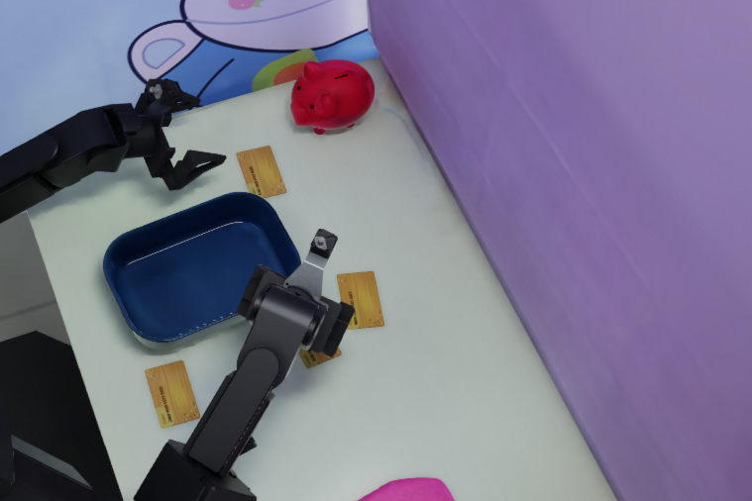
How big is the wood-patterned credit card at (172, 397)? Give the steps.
True size ≈ 8.6 cm
Edges: (164, 364), (180, 423)
Apparent size = √((180 − 164)² + (423 − 364)²) = 61 px
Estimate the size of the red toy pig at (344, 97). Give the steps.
True size ≈ 12.4 cm
Edges: (291, 97), (374, 97)
Apparent size = 374 − 291 = 83 px
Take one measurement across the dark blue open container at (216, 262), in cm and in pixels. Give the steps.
True size ≈ 25.6 cm
Edges: (117, 303), (288, 233)
Apparent size = √((288 − 117)² + (303 − 233)²) = 185 px
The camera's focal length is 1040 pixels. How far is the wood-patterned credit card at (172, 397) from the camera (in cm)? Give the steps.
Depth = focal length × true size / apparent size = 1040 × 8.6 / 61 = 146.6 cm
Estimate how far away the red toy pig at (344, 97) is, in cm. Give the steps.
Depth = focal length × true size / apparent size = 1040 × 12.4 / 83 = 155.4 cm
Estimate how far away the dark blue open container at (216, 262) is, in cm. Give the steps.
Depth = focal length × true size / apparent size = 1040 × 25.6 / 185 = 143.9 cm
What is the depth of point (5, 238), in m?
2.326
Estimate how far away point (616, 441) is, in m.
1.256
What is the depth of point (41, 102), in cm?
145.4
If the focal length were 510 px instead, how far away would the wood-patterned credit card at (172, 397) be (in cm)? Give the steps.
Depth = focal length × true size / apparent size = 510 × 8.6 / 61 = 71.9 cm
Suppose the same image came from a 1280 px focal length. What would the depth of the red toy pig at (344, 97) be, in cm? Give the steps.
Depth = focal length × true size / apparent size = 1280 × 12.4 / 83 = 191.2 cm
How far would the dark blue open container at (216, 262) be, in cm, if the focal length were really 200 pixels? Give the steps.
Depth = focal length × true size / apparent size = 200 × 25.6 / 185 = 27.7 cm
